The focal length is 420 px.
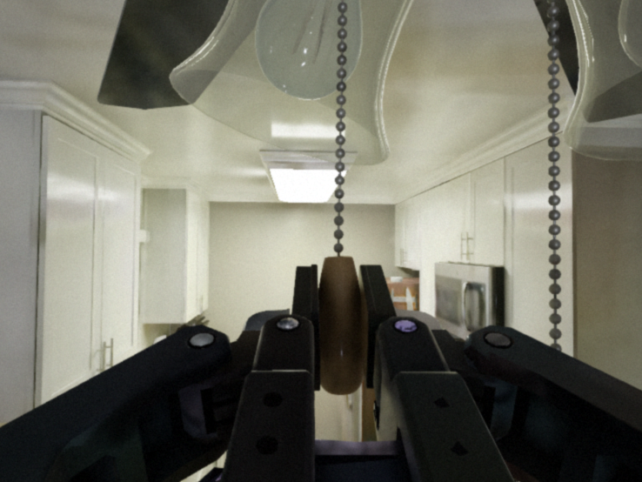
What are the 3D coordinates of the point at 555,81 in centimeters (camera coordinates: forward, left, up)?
(12.1, -6.7, 4.6)

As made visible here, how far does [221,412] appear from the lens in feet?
0.290

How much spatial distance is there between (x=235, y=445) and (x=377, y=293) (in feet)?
0.218

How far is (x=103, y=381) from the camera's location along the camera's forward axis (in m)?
0.076

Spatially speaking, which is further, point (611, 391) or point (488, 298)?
point (488, 298)

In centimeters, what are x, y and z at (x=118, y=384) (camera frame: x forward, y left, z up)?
(7.6, 3.6, -2.6)

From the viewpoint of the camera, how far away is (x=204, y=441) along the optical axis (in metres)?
0.091

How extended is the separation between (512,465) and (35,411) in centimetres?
9.0

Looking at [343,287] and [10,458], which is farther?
[343,287]

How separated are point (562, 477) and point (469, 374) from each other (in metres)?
0.023

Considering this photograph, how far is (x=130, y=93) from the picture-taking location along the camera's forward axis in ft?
1.973

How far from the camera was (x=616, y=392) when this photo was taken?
0.074 m

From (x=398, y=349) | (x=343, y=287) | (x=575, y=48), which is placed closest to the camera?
(x=398, y=349)

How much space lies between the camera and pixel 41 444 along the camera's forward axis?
63 mm

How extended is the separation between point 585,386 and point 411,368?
0.030 m

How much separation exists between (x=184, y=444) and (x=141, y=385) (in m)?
0.024

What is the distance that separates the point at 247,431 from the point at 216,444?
38 millimetres

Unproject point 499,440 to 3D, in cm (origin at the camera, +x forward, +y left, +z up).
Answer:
(9.3, -3.9, -4.4)

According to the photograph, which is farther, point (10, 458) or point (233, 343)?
point (233, 343)

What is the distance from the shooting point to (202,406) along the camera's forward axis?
3.45 inches

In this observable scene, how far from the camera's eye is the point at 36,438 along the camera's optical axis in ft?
0.209

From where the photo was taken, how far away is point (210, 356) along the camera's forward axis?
0.278ft

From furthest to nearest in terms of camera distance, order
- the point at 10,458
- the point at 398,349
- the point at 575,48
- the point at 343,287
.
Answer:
the point at 575,48 > the point at 343,287 > the point at 398,349 > the point at 10,458
